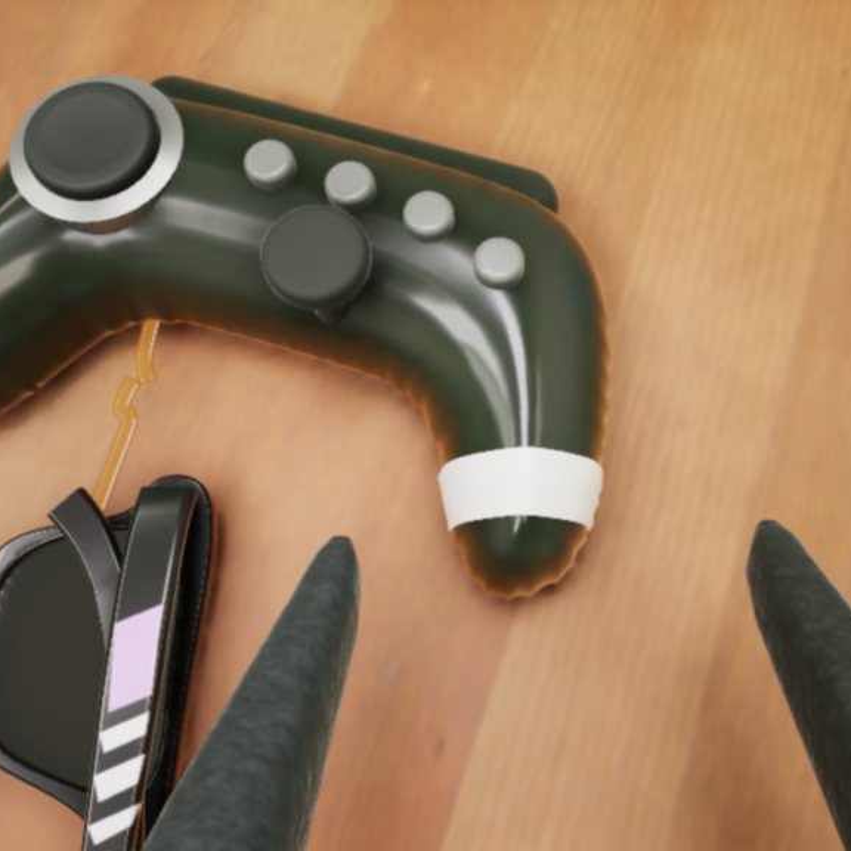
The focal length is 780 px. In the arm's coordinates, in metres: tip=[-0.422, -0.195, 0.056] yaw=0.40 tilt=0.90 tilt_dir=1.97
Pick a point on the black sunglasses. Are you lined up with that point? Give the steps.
Black sunglasses: at (71, 675)
Going straight down, the gripper lands at: (538, 568)
Gap right in the picture ≈ -0.099 m
Gap up in the picture ≈ -0.021 m
Picture right, in the arm's axes = (cos(yaw), sin(yaw)) = (cos(0.40), sin(0.40)) = (0.921, 0.389)
Picture up, in the arm's axes = (-sin(yaw), cos(yaw)) = (-0.389, 0.921)
Move = gap right · picture right + gap up · picture up = -0.099 · (0.921, 0.389) + (-0.021) · (-0.389, 0.921) = (-0.083, -0.058) m
New position = tip + move = (-0.422, -0.195) + (-0.083, -0.058) = (-0.505, -0.253) m
Length of the move = √((-0.083)² + (-0.058)²) = 0.101 m
Lined up (within 0.02 m)? 0.101 ≥ 0.02, so no
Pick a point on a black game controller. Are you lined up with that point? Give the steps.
Black game controller: at (384, 235)
Going straight down, the gripper lands at: (538, 568)
Gap right in the picture ≈ -0.032 m
Gap up in the picture ≈ 0.067 m
Picture right, in the arm's axes = (cos(yaw), sin(yaw)) = (cos(0.40), sin(0.40)) = (0.921, 0.389)
Picture up, in the arm's axes = (-sin(yaw), cos(yaw)) = (-0.389, 0.921)
Move = gap right · picture right + gap up · picture up = -0.032 · (0.921, 0.389) + 0.067 · (-0.389, 0.921) = (-0.056, 0.049) m
New position = tip + move = (-0.422, -0.195) + (-0.056, 0.049) = (-0.478, -0.146) m
Length of the move = √((-0.056)² + 0.049²) = 0.074 m
Lined up (within 0.02 m)? 0.074 ≥ 0.02, so no
